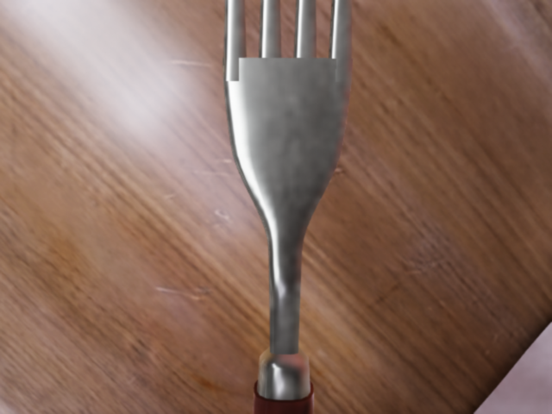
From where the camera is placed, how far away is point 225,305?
264mm

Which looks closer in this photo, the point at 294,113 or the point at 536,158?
the point at 294,113

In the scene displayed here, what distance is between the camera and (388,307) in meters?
0.263

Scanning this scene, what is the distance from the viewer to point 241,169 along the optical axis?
0.341 ft

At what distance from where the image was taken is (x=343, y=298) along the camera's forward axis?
26.2 centimetres

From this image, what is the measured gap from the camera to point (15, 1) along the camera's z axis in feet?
0.766

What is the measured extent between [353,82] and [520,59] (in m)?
0.067

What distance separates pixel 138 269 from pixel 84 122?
67mm

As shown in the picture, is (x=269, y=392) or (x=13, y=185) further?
(x=13, y=185)

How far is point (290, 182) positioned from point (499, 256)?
0.594 ft

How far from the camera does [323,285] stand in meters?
0.261

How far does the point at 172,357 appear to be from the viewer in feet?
0.888

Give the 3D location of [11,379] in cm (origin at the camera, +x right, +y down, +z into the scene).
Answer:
(-12.3, 8.0, 27.5)

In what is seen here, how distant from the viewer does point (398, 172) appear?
248mm

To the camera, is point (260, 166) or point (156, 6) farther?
point (156, 6)

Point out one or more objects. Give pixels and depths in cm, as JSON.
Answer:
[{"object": "fork", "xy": [285, 134], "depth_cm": 10.3}]

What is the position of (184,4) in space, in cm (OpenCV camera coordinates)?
(-3.6, -7.9, 23.3)

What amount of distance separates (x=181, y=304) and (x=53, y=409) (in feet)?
0.269
